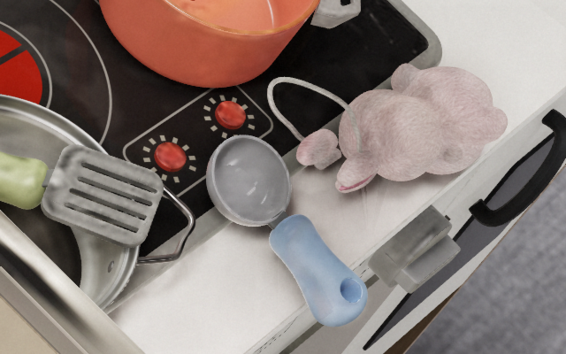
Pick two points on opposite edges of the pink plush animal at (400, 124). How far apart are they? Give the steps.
True size ≈ 8.6 cm
Opposite edges: (295, 136), (505, 114)
Size in the image = √((505 - 295)² + (136 - 114)²) = 211 px
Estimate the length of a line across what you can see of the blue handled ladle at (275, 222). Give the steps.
True size ≈ 8.3 cm
Opposite edges: (222, 142), (343, 325)
Size in the image = √((343 - 222)² + (325 - 142)²) = 219 px
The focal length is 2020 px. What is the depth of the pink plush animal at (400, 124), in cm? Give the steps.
Distance = focal length · true size / size in the image = 2020 · 8.6 / 211 = 82.3 cm
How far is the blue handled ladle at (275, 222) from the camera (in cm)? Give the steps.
Distance = focal length · true size / size in the image = 2020 · 8.3 / 219 = 76.6 cm
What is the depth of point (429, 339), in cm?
161.4
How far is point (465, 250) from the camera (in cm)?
116.9
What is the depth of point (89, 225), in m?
0.700
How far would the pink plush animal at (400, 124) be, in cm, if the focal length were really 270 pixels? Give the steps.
Distance = focal length · true size / size in the image = 270 · 8.6 / 211 = 11.0 cm
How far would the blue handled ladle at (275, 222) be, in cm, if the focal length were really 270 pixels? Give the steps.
Distance = focal length · true size / size in the image = 270 · 8.3 / 219 = 10.2 cm
